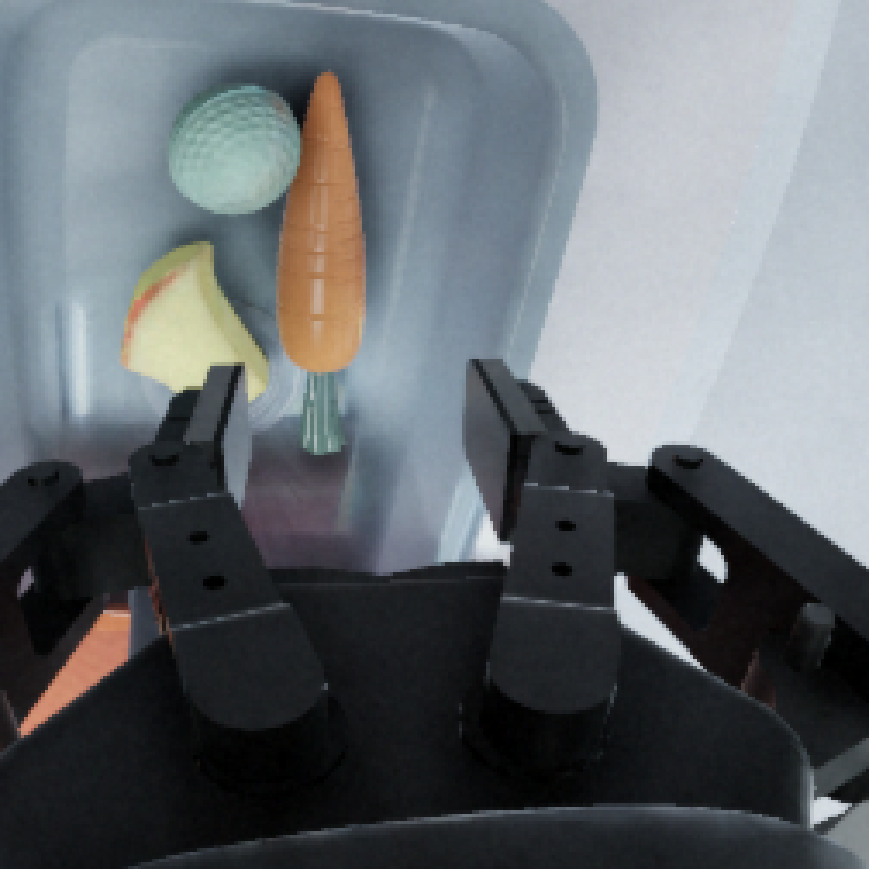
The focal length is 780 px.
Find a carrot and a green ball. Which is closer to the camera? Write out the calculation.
Carrot: at (322, 212), depth ~ 23.5 cm
Green ball: at (236, 143), depth ~ 20.5 cm
Depths: 20.5 < 23.5
Answer: green ball
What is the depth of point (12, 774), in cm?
6.1
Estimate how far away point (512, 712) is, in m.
0.062
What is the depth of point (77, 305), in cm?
26.4
